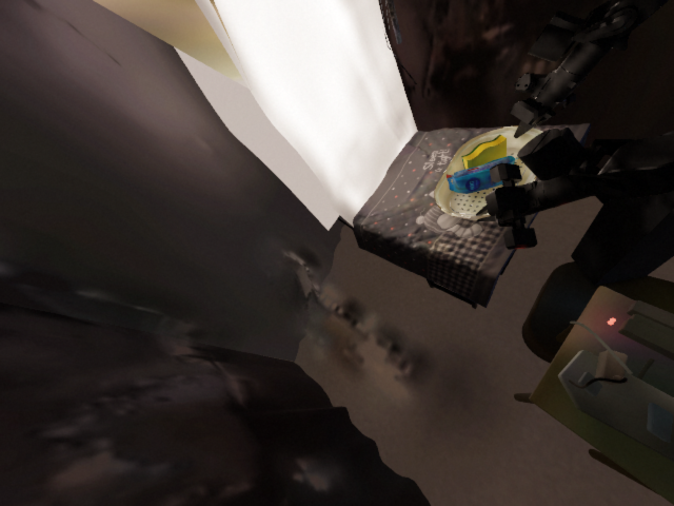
So how far away from us is the spot at pixel (608, 3) in this picture? (in m) Leave out the unit. 0.404
What's the distance to the spot at pixel (643, 266) from the camera position? (in m) Leave out the unit. 0.712
Report the depth value at the spot at pixel (472, 234). (in m) Leave out the unit. 0.582
Compare the spot at pixel (409, 215) with the spot at pixel (431, 283): which one is closer to the camera? spot at pixel (409, 215)
Nearer to camera: the spot at pixel (549, 28), or the spot at pixel (409, 210)? spot at pixel (549, 28)
Using depth, how far is the spot at pixel (472, 234) from the spot at pixel (409, 210)? (in m) Leave out the unit. 0.214
The spot at pixel (431, 283) is how far from the spot at pixel (409, 215)? (in m) Leave out the unit. 0.682
